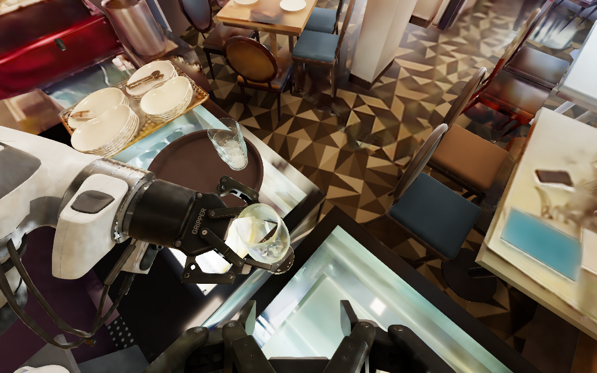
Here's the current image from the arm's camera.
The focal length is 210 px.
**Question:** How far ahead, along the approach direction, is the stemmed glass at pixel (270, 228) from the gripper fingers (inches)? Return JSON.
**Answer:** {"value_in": 5.6}

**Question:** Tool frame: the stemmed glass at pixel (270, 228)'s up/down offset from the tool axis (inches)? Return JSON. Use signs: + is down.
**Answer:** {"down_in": -2.2}

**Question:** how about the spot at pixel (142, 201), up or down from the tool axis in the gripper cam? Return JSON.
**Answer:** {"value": "up"}

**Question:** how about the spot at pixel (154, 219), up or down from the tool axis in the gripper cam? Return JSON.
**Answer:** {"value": "up"}

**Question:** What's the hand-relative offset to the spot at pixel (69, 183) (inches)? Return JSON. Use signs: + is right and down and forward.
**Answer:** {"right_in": -8.5, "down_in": -4.3, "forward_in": 0.2}

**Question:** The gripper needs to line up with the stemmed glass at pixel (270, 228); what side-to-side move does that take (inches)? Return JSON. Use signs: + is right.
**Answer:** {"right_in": -1.7}

